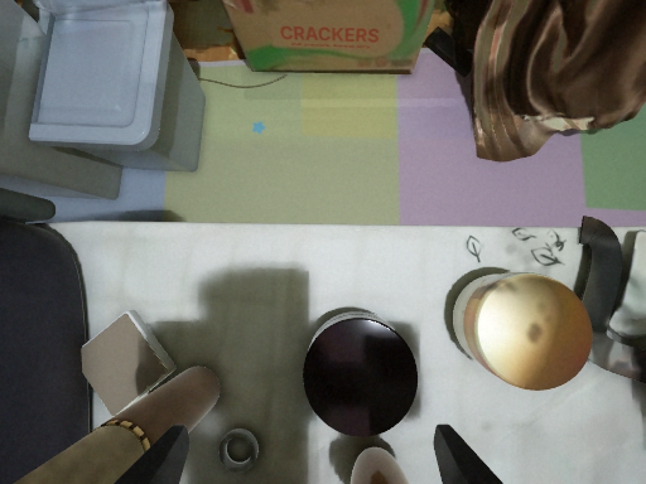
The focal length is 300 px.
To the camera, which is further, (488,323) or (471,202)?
(471,202)

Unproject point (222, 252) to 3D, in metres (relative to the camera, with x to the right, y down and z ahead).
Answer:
(-0.079, 0.008, 0.235)

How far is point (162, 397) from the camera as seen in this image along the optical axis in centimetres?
17.0

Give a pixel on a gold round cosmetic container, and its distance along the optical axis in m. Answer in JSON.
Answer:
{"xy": [535, 318], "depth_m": 0.179}

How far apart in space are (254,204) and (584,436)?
0.598 meters

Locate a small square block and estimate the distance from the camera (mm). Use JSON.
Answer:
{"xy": [106, 361], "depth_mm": 220}

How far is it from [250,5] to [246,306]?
54.4 centimetres

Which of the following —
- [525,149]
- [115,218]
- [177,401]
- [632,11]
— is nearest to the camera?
[177,401]

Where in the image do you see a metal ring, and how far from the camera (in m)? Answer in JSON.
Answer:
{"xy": [242, 468], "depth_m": 0.211}

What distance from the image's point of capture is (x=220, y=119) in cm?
67.8

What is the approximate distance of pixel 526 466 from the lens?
209 millimetres

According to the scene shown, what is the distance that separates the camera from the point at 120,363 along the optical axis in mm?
219

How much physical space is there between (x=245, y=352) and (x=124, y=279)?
11.3 centimetres

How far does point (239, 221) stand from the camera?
25.62 inches

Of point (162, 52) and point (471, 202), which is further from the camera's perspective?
point (471, 202)

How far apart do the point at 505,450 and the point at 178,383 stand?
0.230 meters

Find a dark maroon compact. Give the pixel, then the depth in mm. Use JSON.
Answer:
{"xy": [358, 400], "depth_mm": 187}

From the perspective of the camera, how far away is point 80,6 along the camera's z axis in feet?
1.561

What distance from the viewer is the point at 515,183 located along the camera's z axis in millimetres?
632

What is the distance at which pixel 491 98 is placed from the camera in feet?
1.896

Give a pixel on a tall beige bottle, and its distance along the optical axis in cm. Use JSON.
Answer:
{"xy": [154, 407], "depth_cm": 15.9}

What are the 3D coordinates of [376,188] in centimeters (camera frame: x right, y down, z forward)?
(11.6, -11.6, 64.5)
